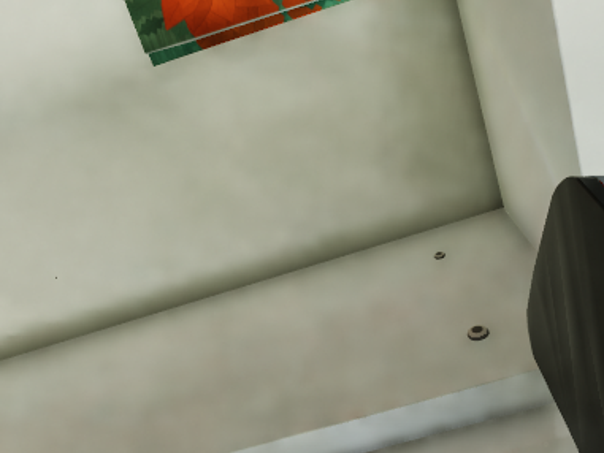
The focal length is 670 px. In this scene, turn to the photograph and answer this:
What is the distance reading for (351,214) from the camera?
0.311 meters

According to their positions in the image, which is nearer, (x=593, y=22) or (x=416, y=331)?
(x=593, y=22)

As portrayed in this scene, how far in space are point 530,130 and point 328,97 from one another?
91 millimetres

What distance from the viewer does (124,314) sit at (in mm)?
330

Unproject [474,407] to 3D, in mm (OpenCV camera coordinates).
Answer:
(57, 60, 228)

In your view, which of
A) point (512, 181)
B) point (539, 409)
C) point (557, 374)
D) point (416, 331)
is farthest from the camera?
point (512, 181)

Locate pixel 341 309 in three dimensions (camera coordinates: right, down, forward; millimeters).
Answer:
(17, 35, 284)

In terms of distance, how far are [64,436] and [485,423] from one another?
0.162 metres

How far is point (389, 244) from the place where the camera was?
31.7 centimetres

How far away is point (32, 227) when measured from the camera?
30.6 cm

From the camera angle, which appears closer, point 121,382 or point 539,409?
point 539,409

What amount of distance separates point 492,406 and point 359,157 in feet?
0.397

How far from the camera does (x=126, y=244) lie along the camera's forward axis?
31.3cm

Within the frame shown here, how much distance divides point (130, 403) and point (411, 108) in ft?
0.559

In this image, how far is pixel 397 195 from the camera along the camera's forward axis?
30.8 centimetres

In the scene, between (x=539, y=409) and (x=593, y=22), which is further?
(x=539, y=409)

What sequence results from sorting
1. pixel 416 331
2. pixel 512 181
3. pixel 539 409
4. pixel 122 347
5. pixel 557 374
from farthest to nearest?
pixel 122 347 → pixel 512 181 → pixel 416 331 → pixel 539 409 → pixel 557 374

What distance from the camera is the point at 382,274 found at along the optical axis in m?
0.297

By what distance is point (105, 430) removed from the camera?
264mm

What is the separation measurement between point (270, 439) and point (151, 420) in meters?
0.055

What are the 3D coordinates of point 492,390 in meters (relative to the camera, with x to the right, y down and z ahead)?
(0.062, 0.054, 0.225)

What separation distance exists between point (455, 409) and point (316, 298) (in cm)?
8.8

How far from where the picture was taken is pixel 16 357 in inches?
13.28
